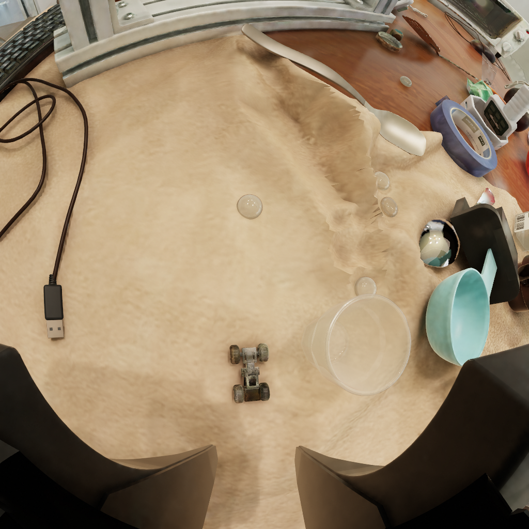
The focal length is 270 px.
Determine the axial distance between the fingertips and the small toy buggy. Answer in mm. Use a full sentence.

Looking down the gripper's axis, the fingertips are behind the small toy buggy by 55 millimetres.

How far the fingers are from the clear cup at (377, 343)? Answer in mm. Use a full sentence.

The gap from the gripper tips to the clear cup at (377, 343) is around 93 millimetres.

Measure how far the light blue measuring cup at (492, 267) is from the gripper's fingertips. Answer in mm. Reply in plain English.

Straight-line range from the fingertips to the light blue measuring cup at (492, 267): 225 millimetres.

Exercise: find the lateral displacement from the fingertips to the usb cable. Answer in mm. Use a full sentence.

The side offset from the fingertips to the usb cable works out to 137 millimetres left.

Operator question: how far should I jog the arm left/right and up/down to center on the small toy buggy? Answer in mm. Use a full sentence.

The lateral and vertical move bringing the gripper in line with the small toy buggy is 4 millimetres left and 3 millimetres up.

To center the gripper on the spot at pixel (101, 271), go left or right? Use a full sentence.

In this image, the spot at pixel (101, 271) sits on the gripper's left.

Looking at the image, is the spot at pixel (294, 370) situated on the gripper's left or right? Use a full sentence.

Aligning the TCP with the spot at pixel (294, 370) requires a shift to the right.

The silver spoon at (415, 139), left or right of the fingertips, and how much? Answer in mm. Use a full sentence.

Measured sideways from the fingers, the position of the silver spoon at (415, 139) is 155 millimetres right.

